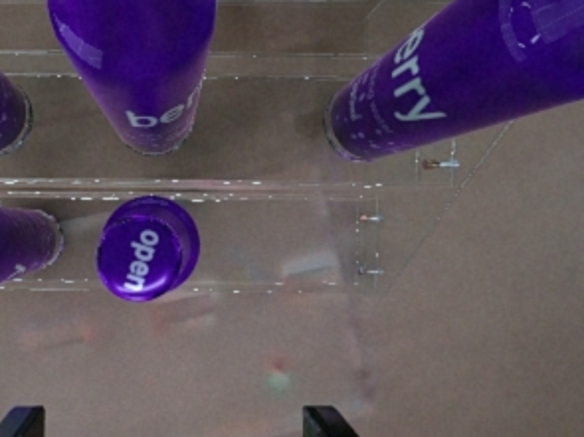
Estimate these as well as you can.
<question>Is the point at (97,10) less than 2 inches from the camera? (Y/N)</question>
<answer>N</answer>
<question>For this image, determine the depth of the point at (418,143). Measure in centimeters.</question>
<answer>It's roughly 20.1 centimeters from the lens.</answer>
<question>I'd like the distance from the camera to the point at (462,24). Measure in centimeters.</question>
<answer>Roughly 14.3 centimeters from the viewpoint.</answer>
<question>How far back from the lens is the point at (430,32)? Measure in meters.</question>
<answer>Close to 0.159 meters.</answer>
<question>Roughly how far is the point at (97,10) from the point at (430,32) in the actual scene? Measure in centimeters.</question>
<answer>~12.1 centimeters</answer>
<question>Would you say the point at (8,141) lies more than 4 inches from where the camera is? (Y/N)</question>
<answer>Y</answer>
